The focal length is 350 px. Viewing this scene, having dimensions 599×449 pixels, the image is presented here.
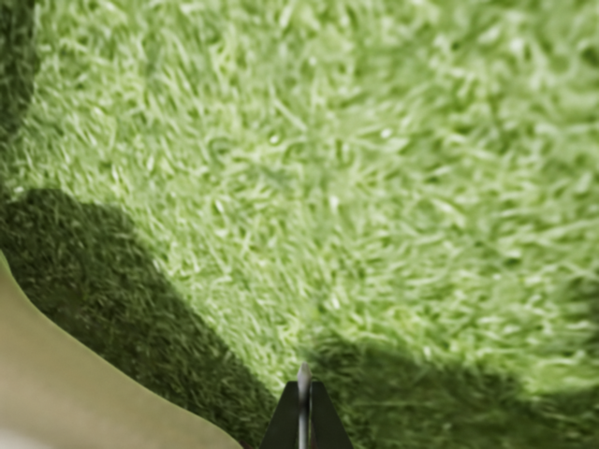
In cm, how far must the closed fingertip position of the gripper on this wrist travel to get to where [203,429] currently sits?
4.0

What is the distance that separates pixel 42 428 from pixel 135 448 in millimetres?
26

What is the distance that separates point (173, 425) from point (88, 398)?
0.095 ft

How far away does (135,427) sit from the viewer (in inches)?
4.34

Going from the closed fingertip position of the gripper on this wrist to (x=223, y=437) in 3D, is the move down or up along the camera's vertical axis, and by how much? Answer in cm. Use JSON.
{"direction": "down", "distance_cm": 2.3}

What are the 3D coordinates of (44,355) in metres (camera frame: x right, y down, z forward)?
(-0.078, 0.040, 0.106)

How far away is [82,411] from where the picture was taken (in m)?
0.104

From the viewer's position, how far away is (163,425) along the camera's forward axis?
116 millimetres

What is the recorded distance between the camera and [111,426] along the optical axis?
10.6 cm

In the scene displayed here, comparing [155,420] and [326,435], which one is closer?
[326,435]

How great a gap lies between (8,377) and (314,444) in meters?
0.088

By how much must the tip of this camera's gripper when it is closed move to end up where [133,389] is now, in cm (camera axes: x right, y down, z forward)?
(-5.8, 0.0, 0.1)

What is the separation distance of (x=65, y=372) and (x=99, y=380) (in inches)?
0.41

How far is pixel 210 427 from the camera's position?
129mm

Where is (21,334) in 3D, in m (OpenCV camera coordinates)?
(-0.085, 0.034, 0.106)

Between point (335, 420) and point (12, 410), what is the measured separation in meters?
0.089

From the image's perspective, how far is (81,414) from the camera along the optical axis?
4.06 inches

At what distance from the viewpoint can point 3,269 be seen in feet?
0.389

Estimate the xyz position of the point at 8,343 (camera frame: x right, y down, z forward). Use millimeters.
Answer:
(-86, 35, 102)

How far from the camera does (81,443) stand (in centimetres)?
10.0

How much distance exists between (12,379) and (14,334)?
14 millimetres

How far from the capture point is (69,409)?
0.102 metres
